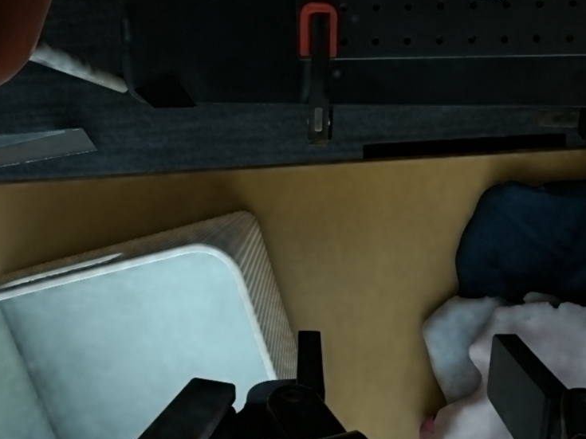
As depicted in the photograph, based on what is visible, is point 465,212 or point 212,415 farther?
point 465,212

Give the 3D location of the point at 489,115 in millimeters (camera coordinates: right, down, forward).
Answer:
(432, -229, 1181)

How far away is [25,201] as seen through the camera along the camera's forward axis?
0.51 meters

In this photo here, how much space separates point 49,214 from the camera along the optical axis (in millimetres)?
510

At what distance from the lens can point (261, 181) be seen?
488 millimetres

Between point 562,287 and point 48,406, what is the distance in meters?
0.51

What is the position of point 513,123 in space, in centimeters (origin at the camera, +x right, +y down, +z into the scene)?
(48.7, -21.0, 118.0)

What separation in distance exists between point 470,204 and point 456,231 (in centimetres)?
2.7

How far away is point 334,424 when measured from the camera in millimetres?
106

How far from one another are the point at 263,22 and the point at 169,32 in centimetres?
7.8

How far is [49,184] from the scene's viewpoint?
0.50 m

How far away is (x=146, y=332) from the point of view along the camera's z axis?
52.4 cm

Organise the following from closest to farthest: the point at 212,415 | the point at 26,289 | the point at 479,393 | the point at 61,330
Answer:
the point at 212,415
the point at 26,289
the point at 479,393
the point at 61,330

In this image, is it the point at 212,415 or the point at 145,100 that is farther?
the point at 145,100

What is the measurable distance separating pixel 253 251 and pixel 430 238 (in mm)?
170

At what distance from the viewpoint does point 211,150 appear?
4.080 ft

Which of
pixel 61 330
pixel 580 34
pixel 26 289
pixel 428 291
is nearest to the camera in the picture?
pixel 26 289

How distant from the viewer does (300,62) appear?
1.477 ft

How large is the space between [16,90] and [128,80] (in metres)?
0.94

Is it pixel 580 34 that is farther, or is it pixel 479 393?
pixel 479 393

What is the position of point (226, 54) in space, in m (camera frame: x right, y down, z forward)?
(-0.054, -0.136, 0.453)

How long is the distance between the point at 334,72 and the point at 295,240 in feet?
0.50

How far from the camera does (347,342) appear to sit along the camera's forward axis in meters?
0.52
